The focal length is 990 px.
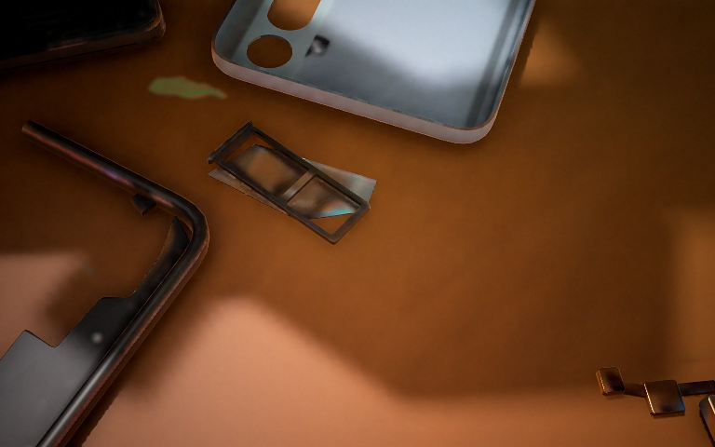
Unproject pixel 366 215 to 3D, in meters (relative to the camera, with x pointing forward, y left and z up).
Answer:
(0.247, -0.002, 0.002)

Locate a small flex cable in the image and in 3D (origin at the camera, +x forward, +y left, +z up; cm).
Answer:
[667,395], at (22.2, -7.0, -3.9)

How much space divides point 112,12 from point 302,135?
0.211ft

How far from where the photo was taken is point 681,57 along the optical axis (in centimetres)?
28.5

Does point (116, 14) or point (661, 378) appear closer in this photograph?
point (661, 378)

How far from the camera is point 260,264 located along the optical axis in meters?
0.237

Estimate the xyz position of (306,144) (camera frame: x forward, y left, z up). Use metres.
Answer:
(0.259, 0.013, 0.021)

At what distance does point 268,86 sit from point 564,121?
8.1 centimetres

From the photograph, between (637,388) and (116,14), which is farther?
(116,14)

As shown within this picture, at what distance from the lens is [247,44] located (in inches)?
10.87

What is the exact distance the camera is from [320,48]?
0.908 feet

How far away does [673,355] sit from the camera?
9.05 inches

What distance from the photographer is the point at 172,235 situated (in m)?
0.237

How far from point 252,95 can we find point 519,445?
11.7 centimetres

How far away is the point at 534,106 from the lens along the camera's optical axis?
27.1 centimetres

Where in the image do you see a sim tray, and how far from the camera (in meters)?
(276, 178), 0.252 meters

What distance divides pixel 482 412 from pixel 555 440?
0.055 feet

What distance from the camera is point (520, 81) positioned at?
0.907ft

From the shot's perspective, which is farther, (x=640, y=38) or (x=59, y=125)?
(x=640, y=38)
